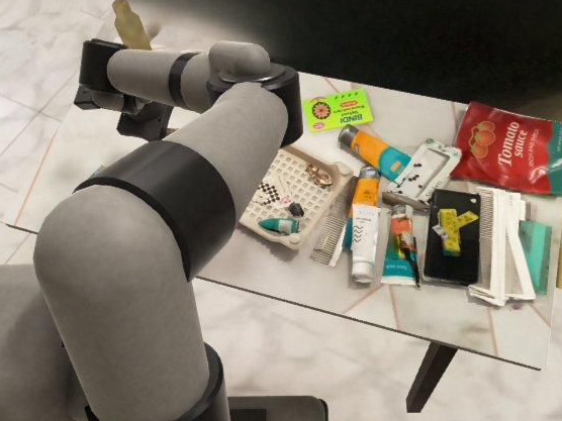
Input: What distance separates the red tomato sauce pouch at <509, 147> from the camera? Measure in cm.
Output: 98.5cm
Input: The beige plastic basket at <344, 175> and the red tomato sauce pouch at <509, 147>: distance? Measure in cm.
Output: 29.6cm
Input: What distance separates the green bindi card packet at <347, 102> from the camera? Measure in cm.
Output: 109.1cm
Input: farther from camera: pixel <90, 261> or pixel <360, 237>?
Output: pixel <360, 237>
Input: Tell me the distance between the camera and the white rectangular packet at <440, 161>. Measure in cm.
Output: 100.2cm
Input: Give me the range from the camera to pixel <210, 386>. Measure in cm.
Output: 39.6cm
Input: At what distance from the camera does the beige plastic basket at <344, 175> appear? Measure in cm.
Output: 96.5cm
